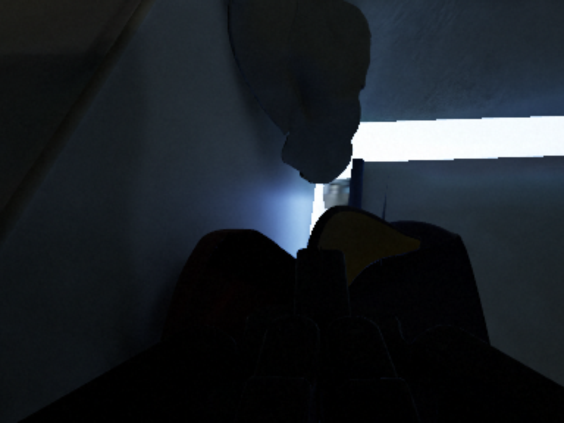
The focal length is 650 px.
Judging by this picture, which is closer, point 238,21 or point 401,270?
point 401,270

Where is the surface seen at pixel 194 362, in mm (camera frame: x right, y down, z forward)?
(-18, 30, 132)

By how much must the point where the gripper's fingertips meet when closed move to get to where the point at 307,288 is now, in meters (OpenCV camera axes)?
(-0.005, 0.000, -0.025)

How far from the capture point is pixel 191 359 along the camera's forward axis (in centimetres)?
13.3

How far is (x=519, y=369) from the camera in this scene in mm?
126

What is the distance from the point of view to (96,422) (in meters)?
0.118

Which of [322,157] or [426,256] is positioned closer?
[426,256]

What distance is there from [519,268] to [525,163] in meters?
0.193

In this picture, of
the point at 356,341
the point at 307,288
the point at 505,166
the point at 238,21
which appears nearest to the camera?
the point at 356,341

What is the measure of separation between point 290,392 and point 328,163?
454mm

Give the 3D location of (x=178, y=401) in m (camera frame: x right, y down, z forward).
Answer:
(-0.023, 0.042, 0.147)

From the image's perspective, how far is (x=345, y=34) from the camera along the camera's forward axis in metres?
0.552

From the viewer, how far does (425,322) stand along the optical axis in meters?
0.360

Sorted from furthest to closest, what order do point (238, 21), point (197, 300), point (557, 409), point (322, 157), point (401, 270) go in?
point (322, 157)
point (238, 21)
point (401, 270)
point (197, 300)
point (557, 409)

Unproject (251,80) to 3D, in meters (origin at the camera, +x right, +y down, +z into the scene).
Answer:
(-0.022, -0.097, 0.484)

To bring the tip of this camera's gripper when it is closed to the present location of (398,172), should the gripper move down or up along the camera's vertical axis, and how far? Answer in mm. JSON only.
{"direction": "up", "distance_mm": 70}

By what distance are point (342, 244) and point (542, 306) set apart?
18.26 inches

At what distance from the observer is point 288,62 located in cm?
50.6

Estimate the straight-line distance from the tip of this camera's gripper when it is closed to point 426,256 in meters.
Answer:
0.185

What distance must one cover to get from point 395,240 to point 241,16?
244 millimetres

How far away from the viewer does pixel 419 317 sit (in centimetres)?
35.9

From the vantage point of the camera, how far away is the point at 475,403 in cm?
14.1

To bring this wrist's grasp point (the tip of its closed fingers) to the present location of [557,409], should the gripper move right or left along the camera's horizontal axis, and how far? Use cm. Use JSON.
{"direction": "right", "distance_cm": 3.9}

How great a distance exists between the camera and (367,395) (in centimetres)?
11.5

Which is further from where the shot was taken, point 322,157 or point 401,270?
point 322,157

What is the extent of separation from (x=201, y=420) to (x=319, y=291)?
0.138 ft

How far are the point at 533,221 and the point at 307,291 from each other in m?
0.643
